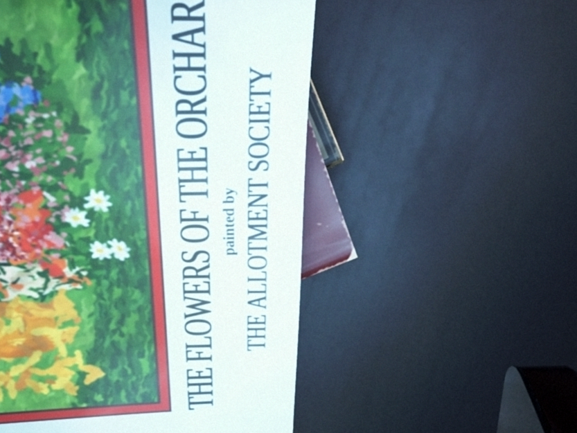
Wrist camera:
From where this photo was taken, how far away is the surface at (x=308, y=347) (mm)?
Answer:
220 mm
Which has the lower depth value, the surface at (x=440, y=273) or the surface at (x=61, y=62)?
Answer:
the surface at (x=61, y=62)
depth check: the surface at (x=64, y=232) beyond the surface at (x=298, y=370)? True or false?
Answer:
false
I'm wondering how far the surface at (x=308, y=347) is from the surface at (x=64, y=232). Give it in mm.
Answer:
98 mm
